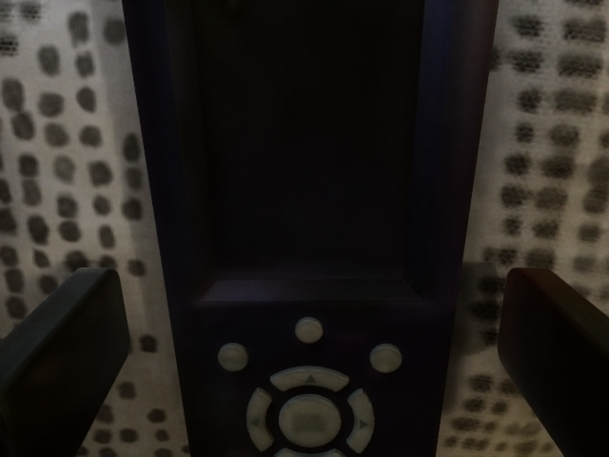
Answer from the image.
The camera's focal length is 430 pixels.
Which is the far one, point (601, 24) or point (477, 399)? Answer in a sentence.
Point (477, 399) lies farther out.

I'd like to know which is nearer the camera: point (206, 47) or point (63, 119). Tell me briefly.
Point (206, 47), I think.

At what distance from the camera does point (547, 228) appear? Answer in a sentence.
It's 3.6 in away.

